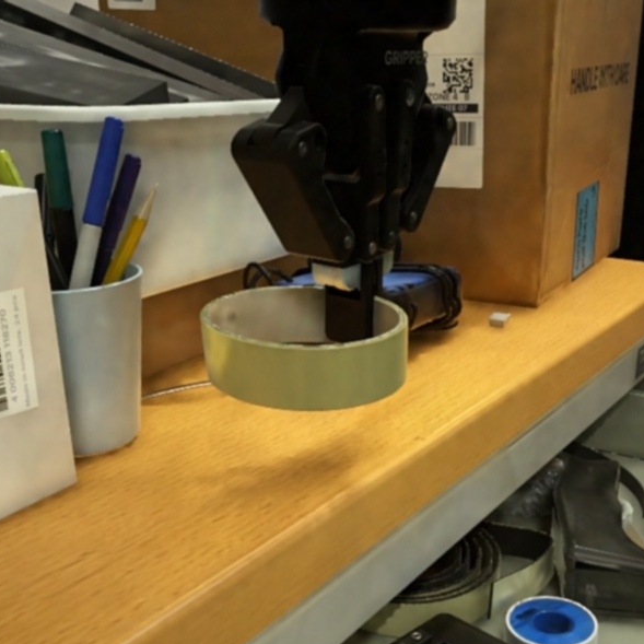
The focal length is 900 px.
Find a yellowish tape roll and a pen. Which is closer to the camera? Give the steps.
Yellowish tape roll: pixel (268, 367), depth: about 32.6 cm
Pen: pixel (88, 246), depth: about 40.0 cm
Depths: 32.6 < 40.0
Answer: yellowish tape roll
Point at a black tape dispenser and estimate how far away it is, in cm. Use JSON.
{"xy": [611, 562], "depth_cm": 55.1}
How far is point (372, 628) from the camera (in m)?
0.543
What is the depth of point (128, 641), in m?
0.285
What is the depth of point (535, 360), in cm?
55.0
